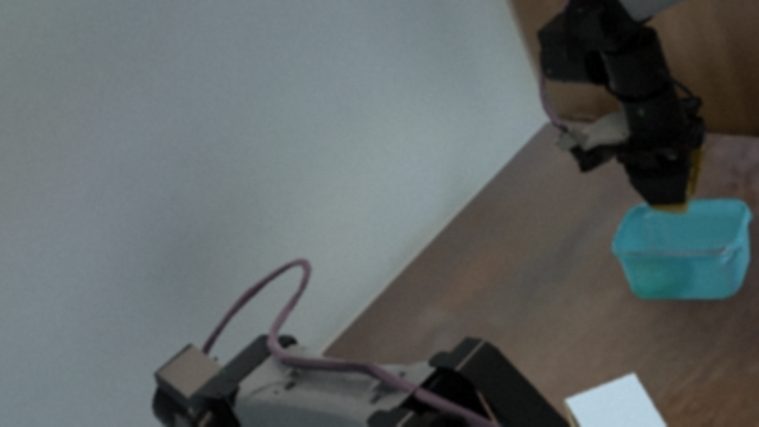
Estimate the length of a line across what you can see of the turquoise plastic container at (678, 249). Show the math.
Physical size: about 13.6 cm
Edges: (612, 249), (749, 249)
Size in the image = 749 - 612 = 137 px
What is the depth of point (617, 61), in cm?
134.3
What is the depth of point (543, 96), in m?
1.452
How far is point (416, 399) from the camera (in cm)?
74.5
